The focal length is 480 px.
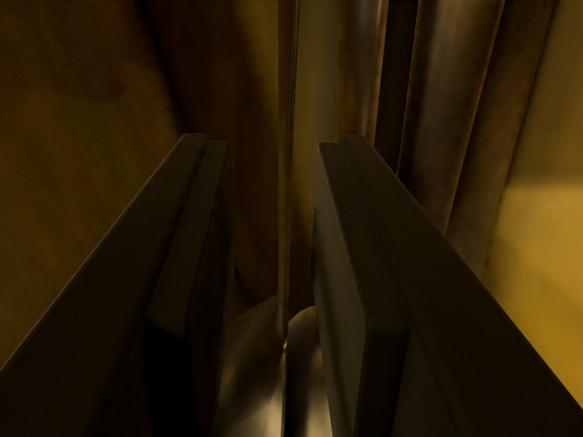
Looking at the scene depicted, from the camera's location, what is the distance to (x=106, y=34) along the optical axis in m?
0.12

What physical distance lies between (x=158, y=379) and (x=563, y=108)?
0.230 ft

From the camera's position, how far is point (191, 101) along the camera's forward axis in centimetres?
12.9

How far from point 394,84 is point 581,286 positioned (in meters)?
0.05

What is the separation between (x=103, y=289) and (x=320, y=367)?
71 mm

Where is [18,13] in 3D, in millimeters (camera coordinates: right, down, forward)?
(-61, -46, 104)

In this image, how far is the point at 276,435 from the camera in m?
0.09

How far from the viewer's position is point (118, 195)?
12.1 cm

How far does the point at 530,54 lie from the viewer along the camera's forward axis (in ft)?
0.24

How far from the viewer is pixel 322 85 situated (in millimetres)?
100

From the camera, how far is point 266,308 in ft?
0.36

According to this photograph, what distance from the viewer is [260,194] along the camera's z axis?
0.13m

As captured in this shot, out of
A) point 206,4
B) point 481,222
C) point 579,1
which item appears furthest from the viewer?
point 206,4

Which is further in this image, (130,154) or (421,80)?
(130,154)

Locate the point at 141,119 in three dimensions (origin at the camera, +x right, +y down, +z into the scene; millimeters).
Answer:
(-40, -27, 126)

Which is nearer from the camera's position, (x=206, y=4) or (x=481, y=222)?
(x=481, y=222)

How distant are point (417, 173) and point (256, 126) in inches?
1.91
